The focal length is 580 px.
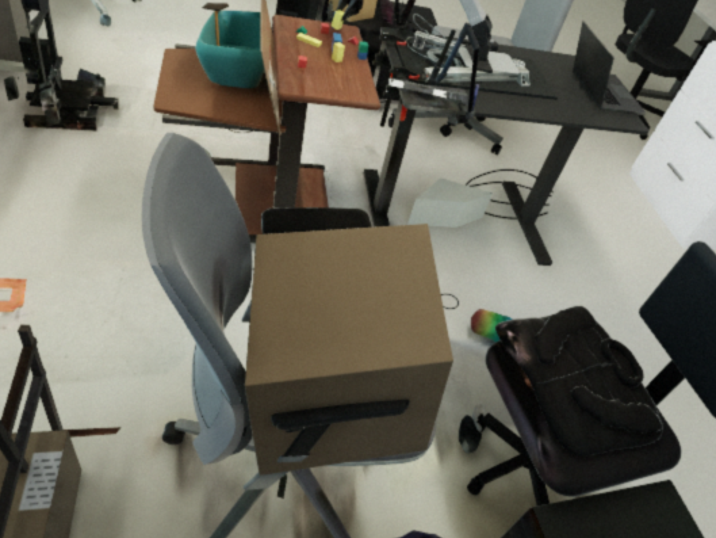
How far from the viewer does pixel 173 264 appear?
89.4cm

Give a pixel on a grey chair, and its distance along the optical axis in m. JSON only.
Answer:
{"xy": [187, 210], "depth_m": 1.102}

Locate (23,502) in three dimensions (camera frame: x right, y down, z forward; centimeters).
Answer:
(-78.1, 54.5, 142.1)

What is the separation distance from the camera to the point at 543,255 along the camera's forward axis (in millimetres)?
2699

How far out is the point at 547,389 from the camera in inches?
60.54

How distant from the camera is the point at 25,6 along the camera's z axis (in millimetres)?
2343

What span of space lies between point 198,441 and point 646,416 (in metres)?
1.136

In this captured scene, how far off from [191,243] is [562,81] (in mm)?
1844

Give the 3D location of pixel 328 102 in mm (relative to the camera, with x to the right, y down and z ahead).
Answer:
(-99, -557, 1937)

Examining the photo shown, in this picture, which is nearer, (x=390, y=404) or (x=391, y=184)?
(x=390, y=404)

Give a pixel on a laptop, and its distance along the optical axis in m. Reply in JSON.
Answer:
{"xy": [597, 80], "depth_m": 2.210}

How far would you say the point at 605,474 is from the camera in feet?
4.674

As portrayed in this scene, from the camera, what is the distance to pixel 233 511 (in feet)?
5.191

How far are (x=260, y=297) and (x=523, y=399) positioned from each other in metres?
0.819

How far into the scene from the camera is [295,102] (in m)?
1.963

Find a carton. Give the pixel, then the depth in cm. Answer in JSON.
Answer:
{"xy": [367, 335], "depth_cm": 106.2}

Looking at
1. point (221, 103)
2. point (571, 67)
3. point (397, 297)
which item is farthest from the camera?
point (571, 67)

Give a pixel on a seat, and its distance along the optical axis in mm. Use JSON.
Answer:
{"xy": [681, 315], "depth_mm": 1522}

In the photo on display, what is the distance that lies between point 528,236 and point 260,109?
1436mm

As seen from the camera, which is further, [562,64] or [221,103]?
[562,64]

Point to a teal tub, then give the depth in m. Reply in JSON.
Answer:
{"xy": [218, 49], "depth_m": 1.970}

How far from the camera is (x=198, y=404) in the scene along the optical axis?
51.17 inches
